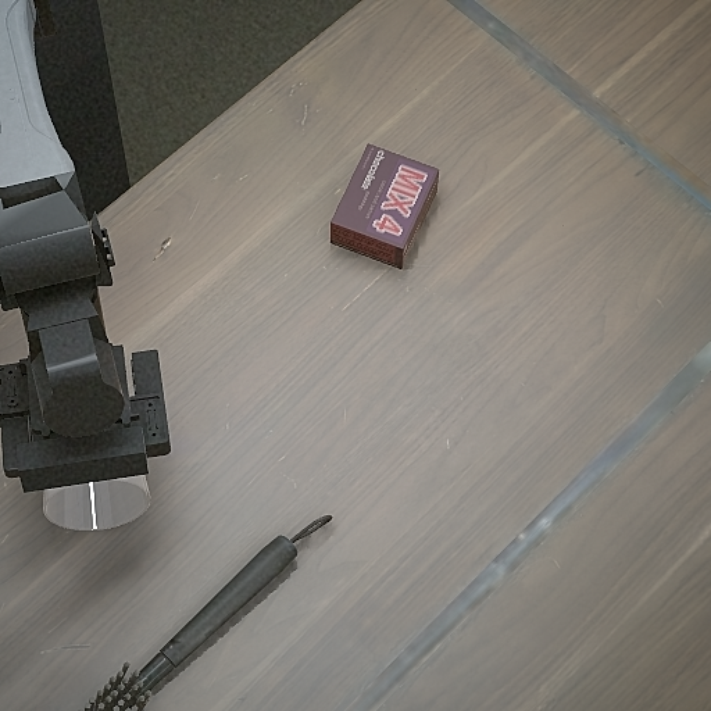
Looking through the camera, the gray brush at (150,676) is about 1.5 m away.
Looking through the camera, the purple pudding box at (396,217) is about 1.7 m away.
Looking through the camera, the surface at (200,453) is about 1.6 m away.
